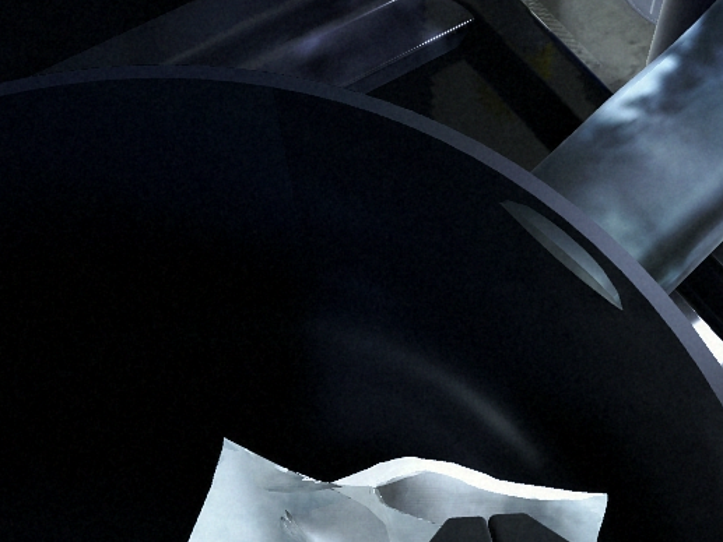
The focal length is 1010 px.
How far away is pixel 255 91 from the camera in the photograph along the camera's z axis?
17.7 cm

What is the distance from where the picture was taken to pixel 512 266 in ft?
0.591

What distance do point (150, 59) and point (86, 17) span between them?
0.020 meters

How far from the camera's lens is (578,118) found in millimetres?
279

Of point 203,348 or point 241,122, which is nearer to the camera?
point 241,122

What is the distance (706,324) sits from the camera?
0.830 ft

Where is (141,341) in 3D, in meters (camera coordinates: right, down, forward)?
(-0.052, 0.017, 0.240)

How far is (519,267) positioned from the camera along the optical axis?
0.586 ft

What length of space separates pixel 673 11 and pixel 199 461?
0.572ft

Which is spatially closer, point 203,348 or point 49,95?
point 49,95

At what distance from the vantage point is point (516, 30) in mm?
297

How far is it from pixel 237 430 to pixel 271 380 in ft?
0.047

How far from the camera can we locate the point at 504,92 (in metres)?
0.295

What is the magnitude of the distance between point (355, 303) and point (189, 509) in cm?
5.8

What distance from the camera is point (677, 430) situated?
158 mm

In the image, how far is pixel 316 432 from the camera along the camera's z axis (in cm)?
22.6

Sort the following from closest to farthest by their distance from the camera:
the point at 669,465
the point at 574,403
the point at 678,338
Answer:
the point at 678,338 < the point at 669,465 < the point at 574,403

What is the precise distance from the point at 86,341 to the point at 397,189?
9.5 centimetres

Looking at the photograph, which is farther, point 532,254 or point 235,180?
point 235,180

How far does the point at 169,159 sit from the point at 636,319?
9.5cm

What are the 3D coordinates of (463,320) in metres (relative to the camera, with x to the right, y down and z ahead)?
(0.021, 0.010, 0.210)

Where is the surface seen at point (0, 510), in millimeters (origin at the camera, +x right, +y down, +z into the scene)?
(-79, 53, 222)

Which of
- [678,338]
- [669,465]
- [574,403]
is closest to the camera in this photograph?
[678,338]
